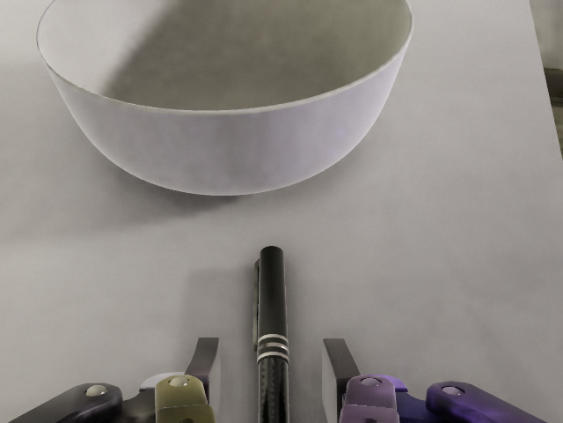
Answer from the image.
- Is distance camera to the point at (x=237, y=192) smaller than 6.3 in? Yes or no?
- no
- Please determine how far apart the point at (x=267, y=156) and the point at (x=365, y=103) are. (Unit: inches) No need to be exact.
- approximately 2 in
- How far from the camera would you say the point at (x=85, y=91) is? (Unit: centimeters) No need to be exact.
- approximately 21 cm
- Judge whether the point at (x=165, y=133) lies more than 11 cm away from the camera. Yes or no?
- yes
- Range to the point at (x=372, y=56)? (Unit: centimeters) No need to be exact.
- approximately 30 cm
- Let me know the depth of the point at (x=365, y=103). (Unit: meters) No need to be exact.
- approximately 0.23 m
